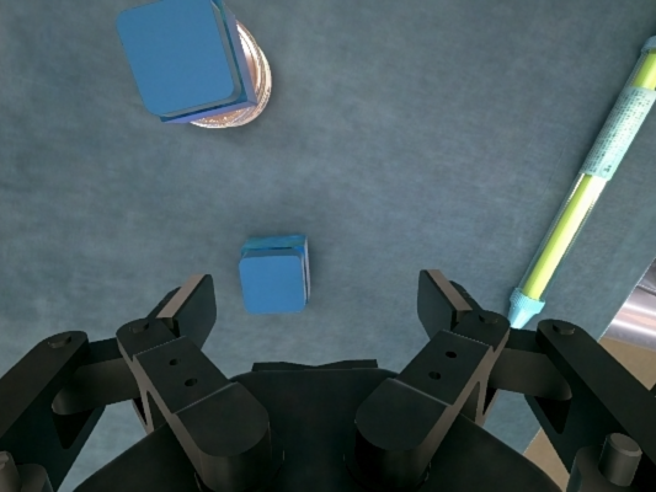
**Question:** What's the distance to pixel column 363, row 373 from the camera position? Use mm. Just the number.
**Answer:** 83

**Question:** distance pixel column 1, row 140 and the blue cube located at column 209, row 76
Use mm. Just the number.
**Answer:** 281

**Question:** What's the length of the vector from the long yellow-green rod located at column 545, row 265 to pixel column 636, row 315? Use mm. Just the number.
**Answer:** 662

**Question:** Could you check which is nearer to the camera, the long yellow-green rod located at column 545, row 265 or the blue cube located at column 209, row 76?
**Answer:** blue cube

**Question:** Say the depth of pixel column 265, row 166. Use mm. Just the number.
**Answer:** 355

**Question:** Checking: how far is pixel column 303, row 340 from my camera right now? Use mm. Just the number.
**Answer:** 418

